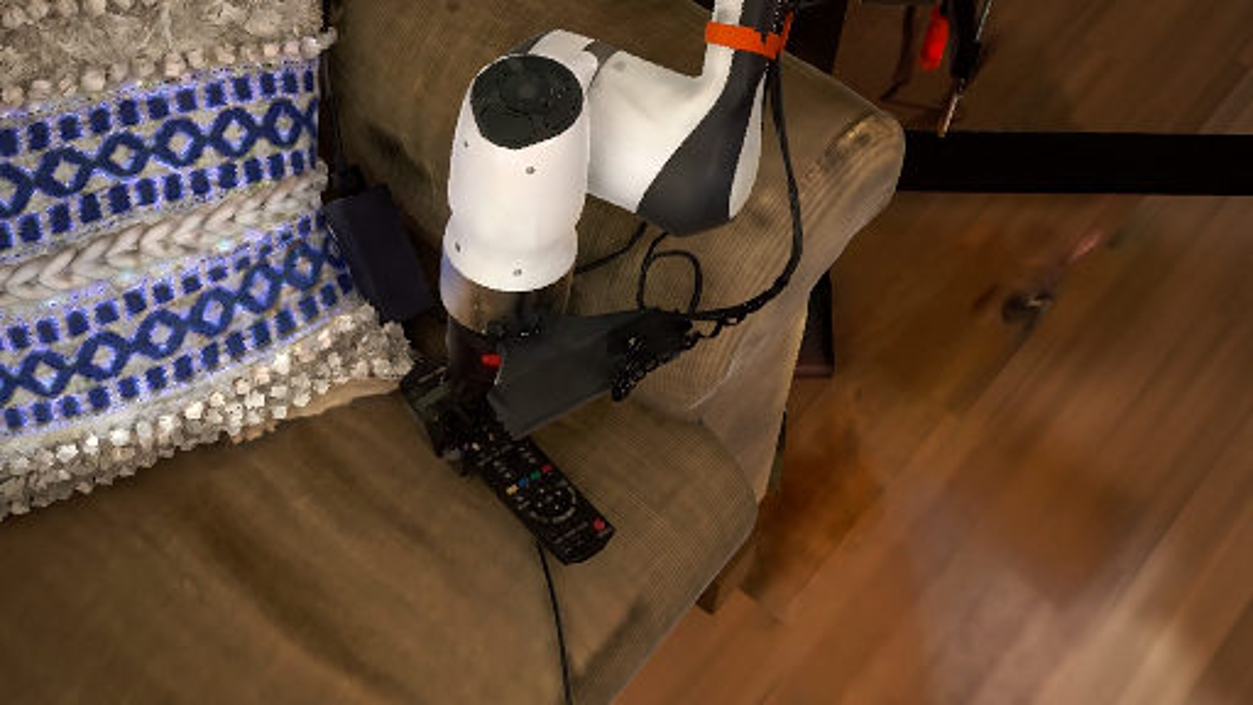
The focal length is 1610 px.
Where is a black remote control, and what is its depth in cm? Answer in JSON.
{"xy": [507, 466], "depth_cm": 119.6}
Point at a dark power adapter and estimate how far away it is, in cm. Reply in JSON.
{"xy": [400, 280], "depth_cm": 129.3}
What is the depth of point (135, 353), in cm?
119.7
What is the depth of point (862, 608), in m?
1.739
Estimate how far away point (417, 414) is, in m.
1.125
